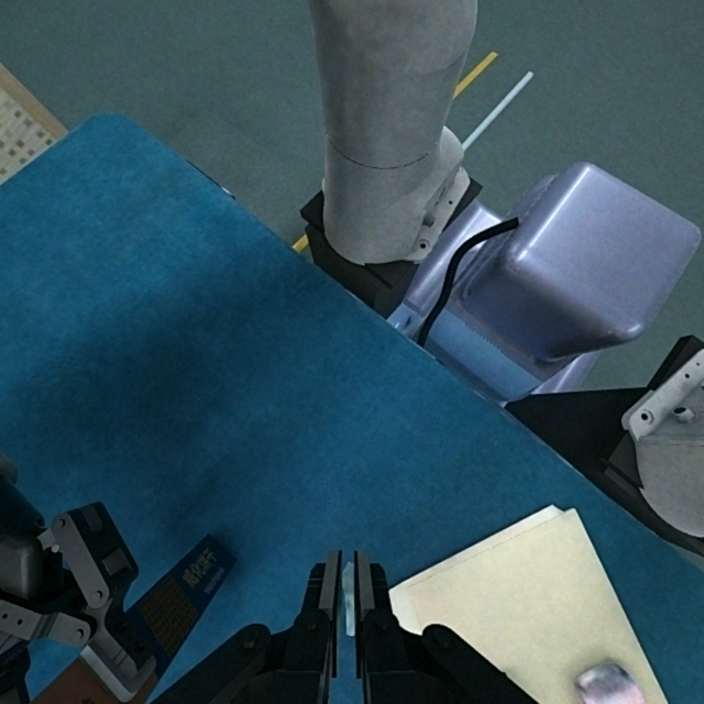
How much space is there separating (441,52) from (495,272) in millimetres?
282

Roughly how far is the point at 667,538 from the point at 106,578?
0.586 m

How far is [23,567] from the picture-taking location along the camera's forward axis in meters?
0.159

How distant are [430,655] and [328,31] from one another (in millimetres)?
299

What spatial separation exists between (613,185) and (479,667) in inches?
21.04

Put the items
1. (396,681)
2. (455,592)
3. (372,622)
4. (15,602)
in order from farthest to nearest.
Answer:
(455,592) → (15,602) → (372,622) → (396,681)

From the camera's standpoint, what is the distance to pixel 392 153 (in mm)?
225

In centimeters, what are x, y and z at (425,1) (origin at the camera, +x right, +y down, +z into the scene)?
(4.1, -19.6, 15.2)

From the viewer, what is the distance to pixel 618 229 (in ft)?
1.169

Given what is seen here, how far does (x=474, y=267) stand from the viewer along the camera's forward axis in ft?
1.599

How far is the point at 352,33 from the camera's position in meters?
0.159

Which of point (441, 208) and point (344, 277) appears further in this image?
point (344, 277)

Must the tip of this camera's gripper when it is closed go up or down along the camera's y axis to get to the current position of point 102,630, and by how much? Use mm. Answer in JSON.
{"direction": "down", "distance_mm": 54}

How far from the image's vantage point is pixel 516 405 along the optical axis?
62.5 cm

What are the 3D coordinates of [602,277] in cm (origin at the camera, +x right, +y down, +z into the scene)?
(31.5, -9.4, 34.3)

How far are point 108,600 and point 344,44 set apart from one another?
0.357m

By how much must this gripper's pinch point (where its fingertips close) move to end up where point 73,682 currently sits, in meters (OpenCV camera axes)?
(-0.142, 0.065, 0.015)

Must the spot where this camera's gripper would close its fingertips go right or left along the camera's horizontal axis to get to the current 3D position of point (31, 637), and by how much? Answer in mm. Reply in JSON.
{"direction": "left", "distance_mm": 171}

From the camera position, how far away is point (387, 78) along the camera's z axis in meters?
0.174

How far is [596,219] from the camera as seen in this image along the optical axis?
1.179 feet

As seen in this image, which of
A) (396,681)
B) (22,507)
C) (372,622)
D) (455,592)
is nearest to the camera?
(396,681)

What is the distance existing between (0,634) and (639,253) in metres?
0.661

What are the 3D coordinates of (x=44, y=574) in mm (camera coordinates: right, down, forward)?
(-188, 136, 167)

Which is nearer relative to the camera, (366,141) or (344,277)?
(366,141)

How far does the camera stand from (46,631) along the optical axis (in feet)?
0.494

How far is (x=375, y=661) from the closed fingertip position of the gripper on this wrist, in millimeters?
52
